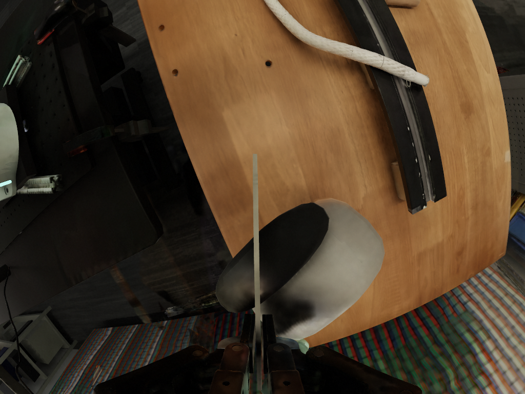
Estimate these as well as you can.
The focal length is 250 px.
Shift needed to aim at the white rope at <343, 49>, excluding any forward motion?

3.7 inches to the right / 9.9 inches up

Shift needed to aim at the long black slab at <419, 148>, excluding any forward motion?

8.4 inches to the right / 5.9 inches up

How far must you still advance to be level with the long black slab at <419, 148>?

5.4 inches

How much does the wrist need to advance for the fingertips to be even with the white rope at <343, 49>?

3.6 inches

